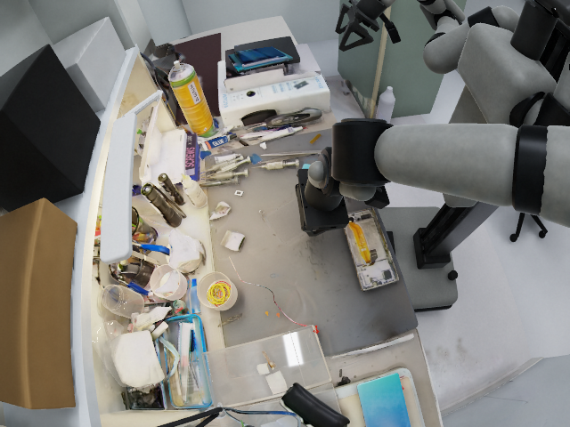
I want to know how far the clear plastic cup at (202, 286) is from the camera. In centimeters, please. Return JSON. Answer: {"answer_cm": 50.1}
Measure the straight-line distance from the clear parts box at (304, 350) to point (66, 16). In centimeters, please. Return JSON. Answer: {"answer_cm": 77.4}
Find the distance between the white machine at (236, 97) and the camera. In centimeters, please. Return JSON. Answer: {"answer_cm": 68.7}
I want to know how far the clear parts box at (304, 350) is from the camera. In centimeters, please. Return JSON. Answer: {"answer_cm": 46.0}
